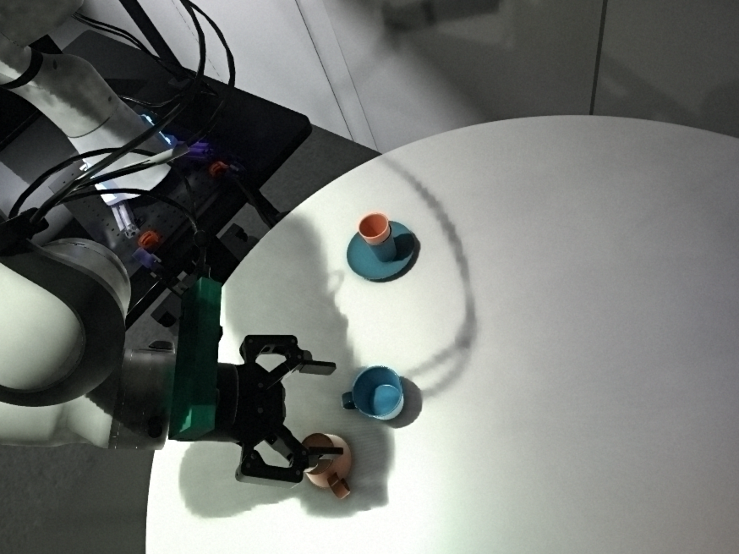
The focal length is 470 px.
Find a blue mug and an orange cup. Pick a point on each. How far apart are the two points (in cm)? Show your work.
Blue mug: at (373, 386), depth: about 57.0 cm
Orange cup: at (370, 231), depth: about 64.4 cm
Offset in the image plane: about 19.3 cm
Depth offset = 64.4 - 57.0 = 7.4 cm
Total distance = sqrt(offset in the image plane^2 + depth offset^2) = sqrt(19.3^2 + 7.4^2) = 20.7 cm
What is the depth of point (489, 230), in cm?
63.8
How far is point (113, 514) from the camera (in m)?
1.790
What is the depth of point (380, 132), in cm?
216.2
